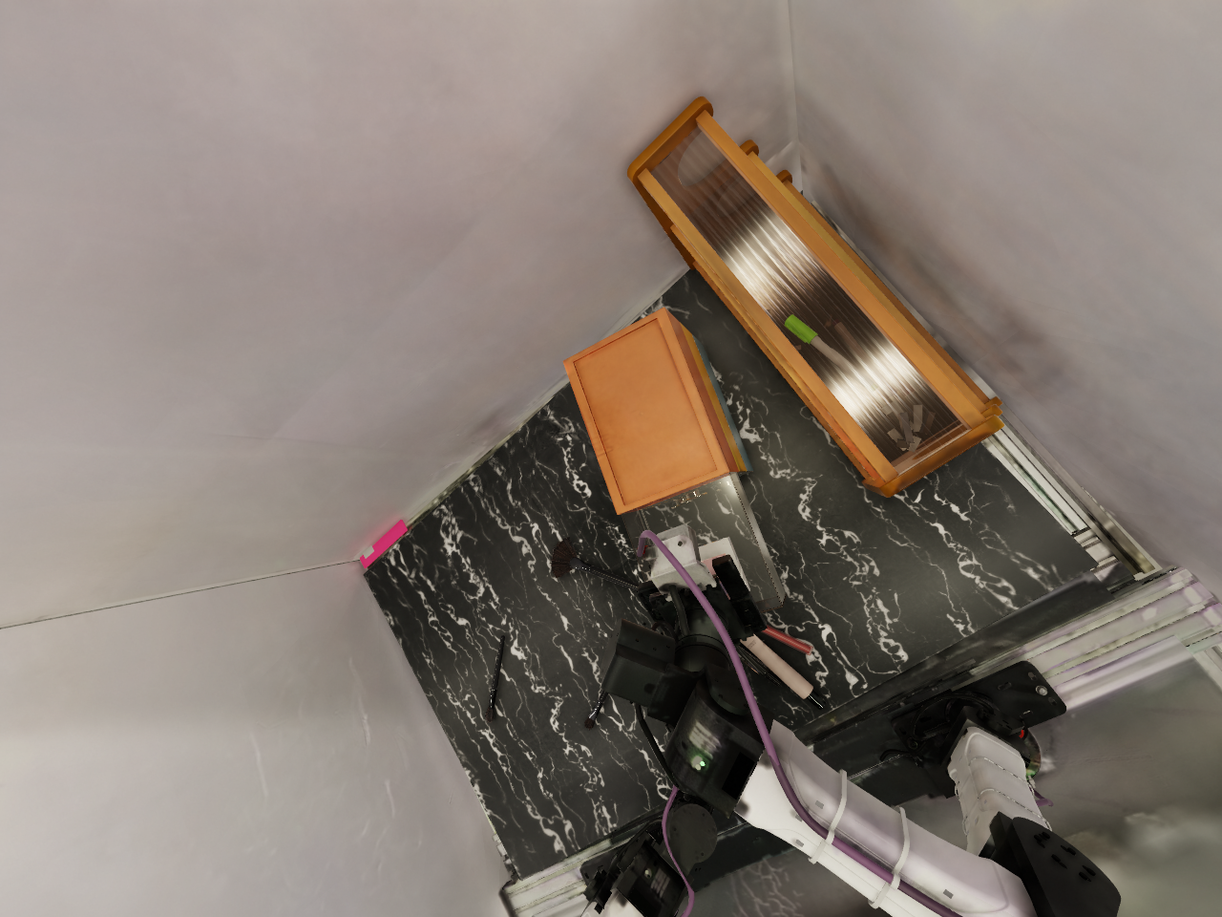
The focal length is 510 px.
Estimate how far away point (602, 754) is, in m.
0.928
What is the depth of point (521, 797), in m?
0.992
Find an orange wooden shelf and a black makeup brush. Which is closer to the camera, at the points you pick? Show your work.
Orange wooden shelf: at (740, 239), depth ≈ 56.7 cm
Black makeup brush: at (564, 555), depth ≈ 95.6 cm
Depths: 56.7 < 95.6
Answer: orange wooden shelf
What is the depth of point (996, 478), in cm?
70.8
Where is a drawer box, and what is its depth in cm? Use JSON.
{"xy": [656, 426], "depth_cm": 67.3}
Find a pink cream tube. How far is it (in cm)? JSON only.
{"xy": [798, 687], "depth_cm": 77.8}
